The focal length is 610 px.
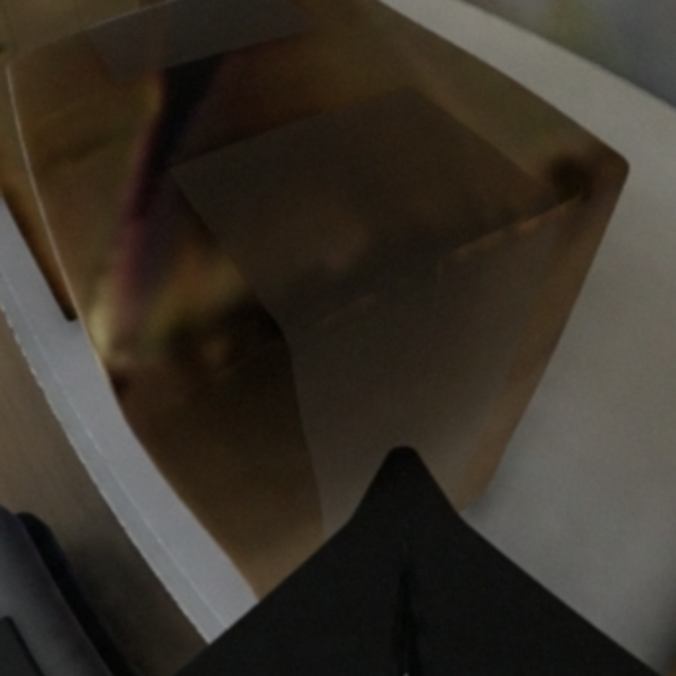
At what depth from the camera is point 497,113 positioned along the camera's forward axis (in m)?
0.094

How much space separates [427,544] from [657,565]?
161mm

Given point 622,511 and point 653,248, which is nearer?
point 622,511

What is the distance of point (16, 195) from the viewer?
0.632 feet

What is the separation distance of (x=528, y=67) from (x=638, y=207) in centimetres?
14.7

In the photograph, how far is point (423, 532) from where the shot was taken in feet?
0.246

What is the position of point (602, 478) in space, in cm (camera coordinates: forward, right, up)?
(20.6, 9.6, -5.4)

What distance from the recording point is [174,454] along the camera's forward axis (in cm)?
7.0

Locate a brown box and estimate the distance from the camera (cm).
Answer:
(232, 310), 7.1 cm

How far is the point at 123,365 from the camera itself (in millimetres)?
66

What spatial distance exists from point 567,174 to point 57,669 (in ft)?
1.731

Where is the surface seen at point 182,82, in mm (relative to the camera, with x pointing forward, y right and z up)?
(100, -29, 45)

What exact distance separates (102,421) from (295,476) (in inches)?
6.07

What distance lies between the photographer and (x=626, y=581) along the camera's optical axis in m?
0.183

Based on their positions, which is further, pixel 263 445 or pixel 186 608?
pixel 186 608

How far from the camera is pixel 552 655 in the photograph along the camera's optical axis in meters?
0.047

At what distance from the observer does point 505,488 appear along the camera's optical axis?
20.7 centimetres

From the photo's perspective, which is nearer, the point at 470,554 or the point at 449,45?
the point at 470,554
